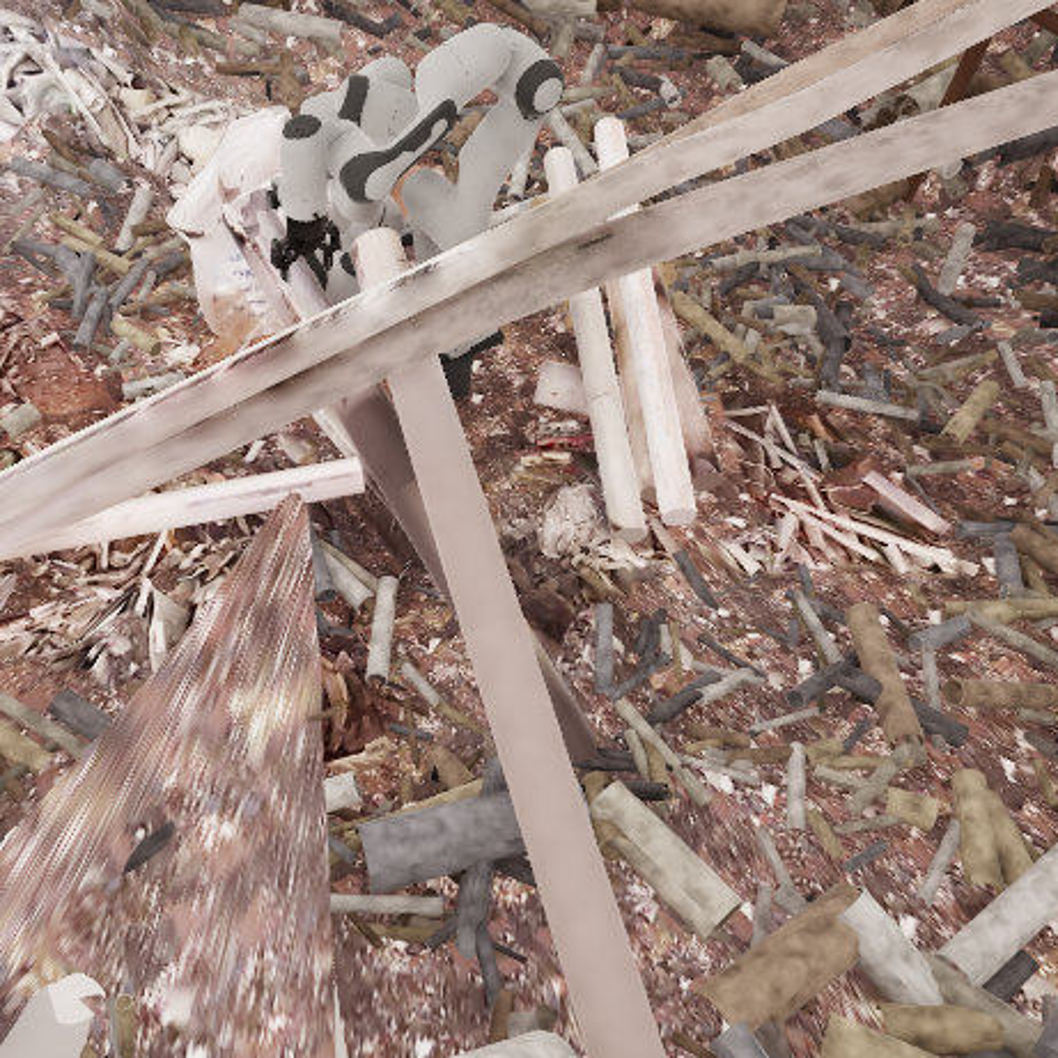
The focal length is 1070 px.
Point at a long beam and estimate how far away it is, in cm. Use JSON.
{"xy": [586, 951], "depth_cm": 157.7}
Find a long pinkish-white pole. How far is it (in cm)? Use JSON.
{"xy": [666, 416], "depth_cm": 232.7}
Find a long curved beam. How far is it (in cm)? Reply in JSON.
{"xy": [627, 187], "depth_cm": 198.7}
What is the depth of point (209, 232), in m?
2.408
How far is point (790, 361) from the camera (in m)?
2.752
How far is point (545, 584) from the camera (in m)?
2.198
